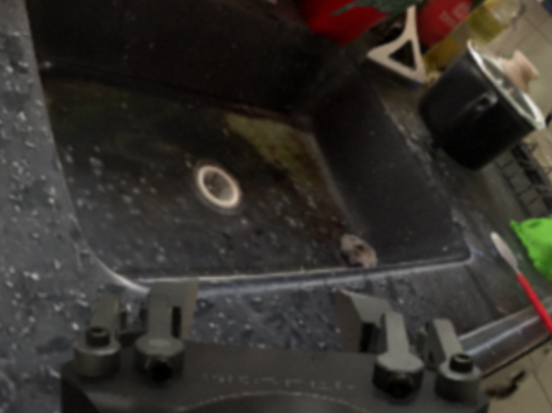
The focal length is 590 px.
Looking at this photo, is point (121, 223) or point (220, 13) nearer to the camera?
point (121, 223)

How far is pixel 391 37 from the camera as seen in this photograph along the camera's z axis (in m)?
0.89

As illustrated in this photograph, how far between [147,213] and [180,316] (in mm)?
356

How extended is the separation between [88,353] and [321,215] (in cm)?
60.9

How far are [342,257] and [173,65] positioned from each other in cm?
29.5

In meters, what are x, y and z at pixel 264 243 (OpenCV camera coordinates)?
(-0.011, 0.038, 0.610)

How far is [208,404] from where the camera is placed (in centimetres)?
9.3

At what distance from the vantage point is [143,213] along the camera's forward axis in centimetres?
51.4

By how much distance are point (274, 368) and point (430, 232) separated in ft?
2.00

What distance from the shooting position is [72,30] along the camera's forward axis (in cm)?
54.1

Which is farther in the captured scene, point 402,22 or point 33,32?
point 402,22

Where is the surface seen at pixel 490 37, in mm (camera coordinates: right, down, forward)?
(353, -270, 888)

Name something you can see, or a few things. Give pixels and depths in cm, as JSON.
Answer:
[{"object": "glass pot lid", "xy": [507, 72], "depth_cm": 78.0}, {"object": "black sink basin", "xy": [272, 59], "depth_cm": 73.8}, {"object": "black milk pot", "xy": [485, 122], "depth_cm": 77.8}]

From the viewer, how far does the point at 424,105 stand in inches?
33.09

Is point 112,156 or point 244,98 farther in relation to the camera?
point 244,98

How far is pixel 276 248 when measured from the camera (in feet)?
2.02

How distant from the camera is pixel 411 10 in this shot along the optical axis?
2.727 ft

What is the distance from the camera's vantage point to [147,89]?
2.044ft
